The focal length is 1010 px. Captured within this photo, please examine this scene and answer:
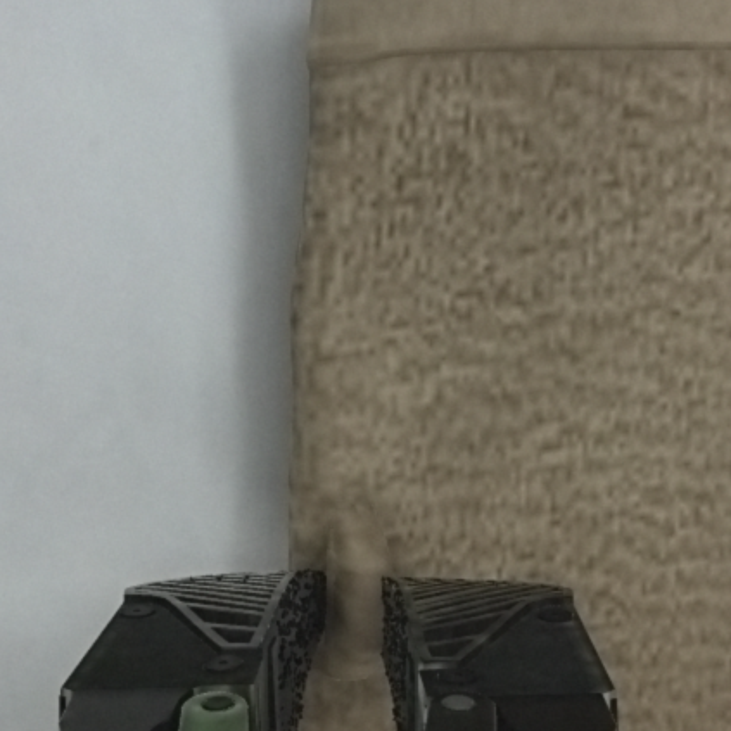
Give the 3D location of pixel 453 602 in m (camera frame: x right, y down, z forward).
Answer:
(0.013, 0.036, 0.153)

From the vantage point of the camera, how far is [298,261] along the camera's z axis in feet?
0.63

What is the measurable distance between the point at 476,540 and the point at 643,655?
0.05 m

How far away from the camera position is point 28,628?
0.20 metres

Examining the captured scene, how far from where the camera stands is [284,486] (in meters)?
0.21

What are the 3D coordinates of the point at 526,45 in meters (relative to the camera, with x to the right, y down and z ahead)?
(0.031, -0.061, 0.192)

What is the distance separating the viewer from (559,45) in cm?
19.4

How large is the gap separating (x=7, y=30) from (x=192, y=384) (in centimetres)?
7.5

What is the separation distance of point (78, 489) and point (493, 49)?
0.384 feet

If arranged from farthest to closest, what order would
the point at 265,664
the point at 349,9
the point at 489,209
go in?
the point at 489,209 → the point at 349,9 → the point at 265,664

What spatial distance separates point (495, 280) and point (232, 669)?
0.343 ft

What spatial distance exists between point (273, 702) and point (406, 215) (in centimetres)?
9.5

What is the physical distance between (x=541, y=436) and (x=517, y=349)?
20mm

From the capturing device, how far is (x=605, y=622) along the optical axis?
0.22 metres

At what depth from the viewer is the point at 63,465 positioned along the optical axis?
19.8 centimetres

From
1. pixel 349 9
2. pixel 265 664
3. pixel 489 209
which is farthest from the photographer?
pixel 489 209

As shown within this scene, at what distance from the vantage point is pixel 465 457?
0.20 m

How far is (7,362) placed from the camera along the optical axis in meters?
0.19

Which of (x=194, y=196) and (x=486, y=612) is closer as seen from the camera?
(x=486, y=612)

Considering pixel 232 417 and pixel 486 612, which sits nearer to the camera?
pixel 486 612

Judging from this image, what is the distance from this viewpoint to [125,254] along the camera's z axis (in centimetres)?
19.6

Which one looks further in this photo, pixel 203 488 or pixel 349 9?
pixel 203 488

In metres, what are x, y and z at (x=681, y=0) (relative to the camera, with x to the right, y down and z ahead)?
(0.063, -0.073, 0.201)
